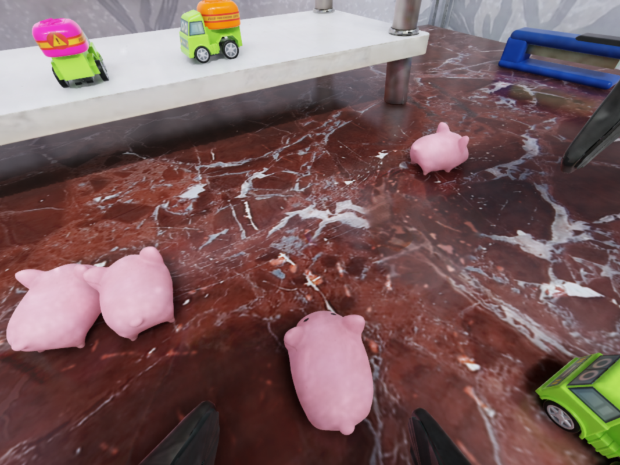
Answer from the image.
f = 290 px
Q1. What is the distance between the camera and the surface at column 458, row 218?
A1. 0.188 m

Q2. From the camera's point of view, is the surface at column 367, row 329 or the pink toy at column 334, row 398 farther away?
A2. The surface at column 367, row 329

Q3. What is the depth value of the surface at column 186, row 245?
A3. 0.182 m

